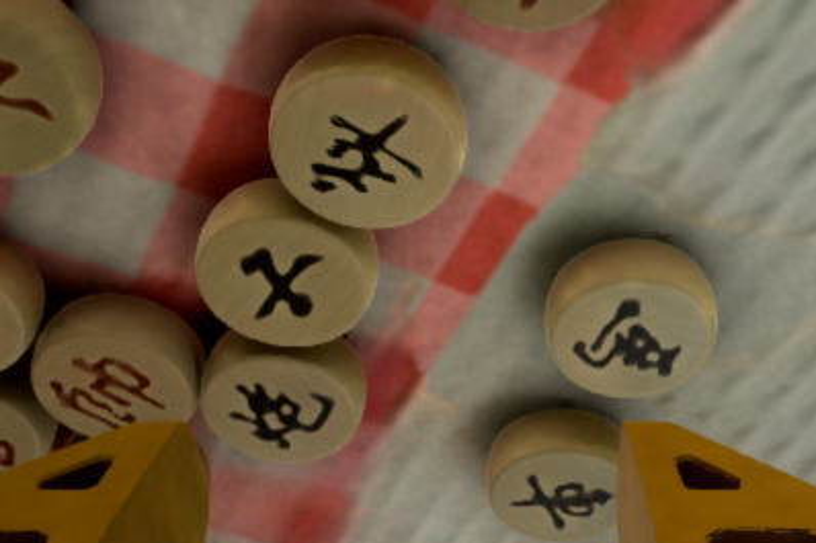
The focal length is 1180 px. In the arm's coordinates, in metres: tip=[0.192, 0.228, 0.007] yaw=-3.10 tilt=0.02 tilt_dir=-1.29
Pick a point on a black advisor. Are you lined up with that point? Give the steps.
Black advisor: pixel (245, 257)
Where the gripper would land: (438, 172)
Offset right in the image ~ -0.029 m
Offset up in the image ~ -0.015 m
Image right, in the arm's axes = (cos(yaw), sin(yaw)) = (cos(-3.10), sin(-3.10)) = (-0.999, -0.042)
Image up, in the arm's axes = (-sin(yaw), cos(yaw)) = (0.042, -0.999)
Move = offset right * image right + offset up * image up = -0.029 * (-0.999, -0.042) + (-0.015) * (0.042, -0.999) = (0.028, 0.016) m
New position = tip + move = (0.192, 0.228) + (0.028, 0.016) = (0.220, 0.244) m
Length of the move = sqrt(0.028**2 + 0.016**2) = 0.032 m
Lined up (within 0.02 m)? 0.032 >= 0.02, so no
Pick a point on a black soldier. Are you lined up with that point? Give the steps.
Black soldier: pixel (353, 113)
Where the gripper would land: (438, 172)
Offset right in the image ~ -0.011 m
Offset up in the image ~ 0.009 m
Image right, in the arm's axes = (cos(yaw), sin(yaw)) = (cos(-3.10), sin(-3.10)) = (-0.999, -0.042)
Image up, in the arm's axes = (-sin(yaw), cos(yaw)) = (0.042, -0.999)
Move = offset right * image right + offset up * image up = -0.011 * (-0.999, -0.042) + 0.009 * (0.042, -0.999) = (0.011, -0.009) m
New position = tip + move = (0.192, 0.228) + (0.011, -0.009) = (0.203, 0.219) m
Length of the move = sqrt(0.011**2 + (-0.009)**2) = 0.014 m
Lined up (within 0.02 m)? 0.014 < 0.02, so yes
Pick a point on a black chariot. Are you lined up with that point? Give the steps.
Black chariot: pixel (546, 482)
Where the gripper would land: (438, 172)
Offset right in the image ~ 0.015 m
Offset up in the image ~ -0.064 m
Image right, in the arm's axes = (cos(yaw), sin(yaw)) = (cos(-3.10), sin(-3.10)) = (-0.999, -0.042)
Image up, in the arm's axes = (-sin(yaw), cos(yaw)) = (0.042, -0.999)
Move = offset right * image right + offset up * image up = 0.015 * (-0.999, -0.042) + (-0.064) * (0.042, -0.999) = (-0.018, 0.063) m
New position = tip + move = (0.192, 0.228) + (-0.018, 0.063) = (0.174, 0.291) m
Length of the move = sqrt((-0.018)**2 + 0.063**2) = 0.066 m
Lined up (within 0.02 m)? 0.066 >= 0.02, so no
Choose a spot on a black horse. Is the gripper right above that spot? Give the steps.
Black horse: pixel (640, 347)
Where the gripper would land: (438, 172)
Offset right in the image ~ 0.030 m
Offset up in the image ~ -0.032 m
Image right, in the arm's axes = (cos(yaw), sin(yaw)) = (cos(-3.10), sin(-3.10)) = (-0.999, -0.042)
Image up, in the arm's axes = (-sin(yaw), cos(yaw)) = (0.042, -0.999)
Move = offset right * image right + offset up * image up = 0.030 * (-0.999, -0.042) + (-0.032) * (0.042, -0.999) = (-0.031, 0.031) m
New position = tip + move = (0.192, 0.228) + (-0.031, 0.031) = (0.161, 0.259) m
Length of the move = sqrt((-0.031)**2 + 0.031**2) = 0.044 m
Lined up (within 0.02 m)? 0.044 >= 0.02, so no
